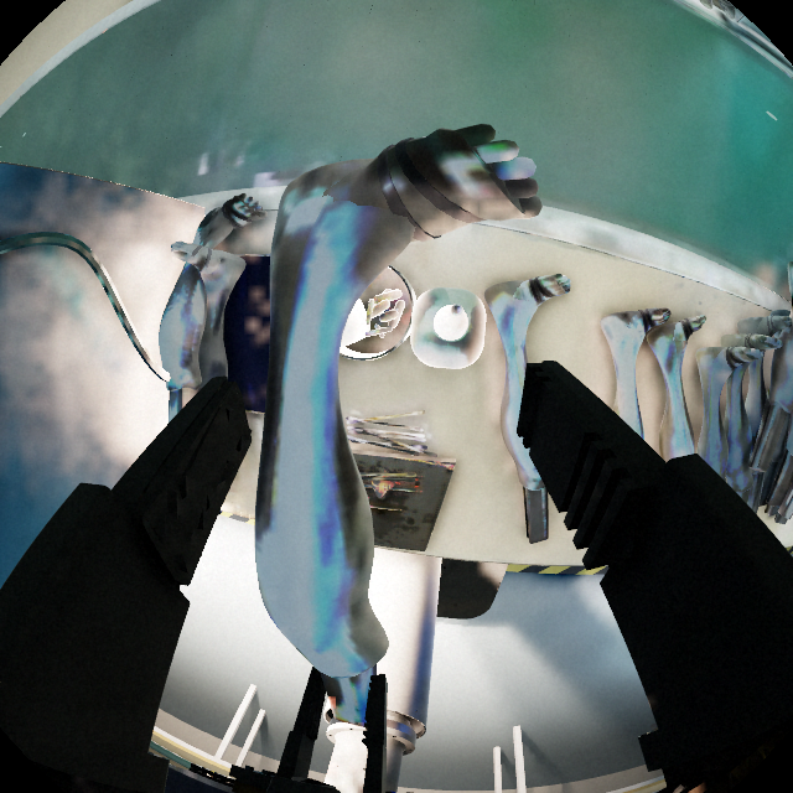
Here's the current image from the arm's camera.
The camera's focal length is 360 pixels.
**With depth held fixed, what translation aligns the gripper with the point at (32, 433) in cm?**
24 cm left, 6 cm down

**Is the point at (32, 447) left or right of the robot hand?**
left

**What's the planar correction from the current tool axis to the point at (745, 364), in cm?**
36 cm right, 5 cm down

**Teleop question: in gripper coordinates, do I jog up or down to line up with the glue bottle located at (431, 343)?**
down

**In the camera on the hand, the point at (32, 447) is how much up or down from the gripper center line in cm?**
7 cm down

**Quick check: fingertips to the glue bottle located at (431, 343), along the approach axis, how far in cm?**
approximately 17 cm

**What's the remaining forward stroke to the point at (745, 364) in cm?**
approximately 15 cm

